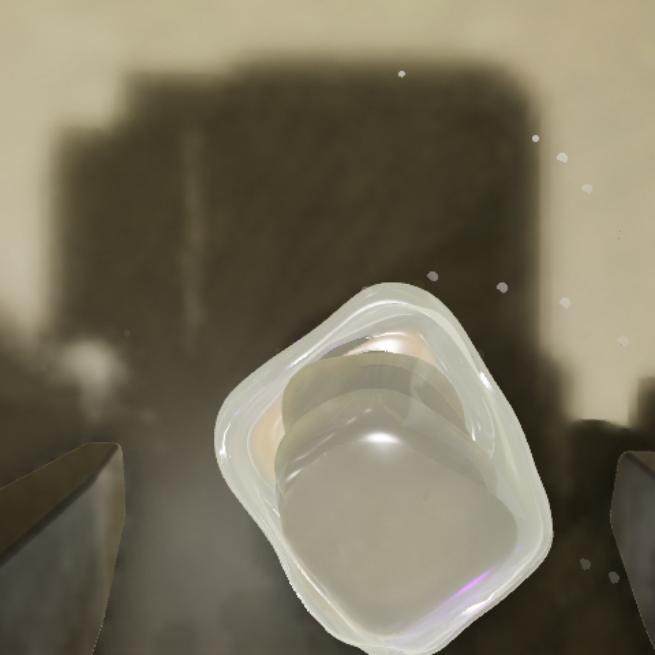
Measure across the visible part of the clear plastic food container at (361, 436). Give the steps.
True size ≈ 4.1 cm
Endpoints: (290, 341), (491, 608)
Size in pixels = sqrt((491 - 290)^2 + (608 - 341)^2) = 334 px
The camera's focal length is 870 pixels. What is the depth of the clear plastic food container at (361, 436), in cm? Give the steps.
Distance = focal length * true size / size in pixels = 870 * 4.1 / 334 = 10.7 cm
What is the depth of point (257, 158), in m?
0.13
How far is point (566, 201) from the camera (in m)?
0.13
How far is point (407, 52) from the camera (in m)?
0.13
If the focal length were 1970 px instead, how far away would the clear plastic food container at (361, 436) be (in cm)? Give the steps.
Distance = focal length * true size / size in pixels = 1970 * 4.1 / 334 = 24.2 cm
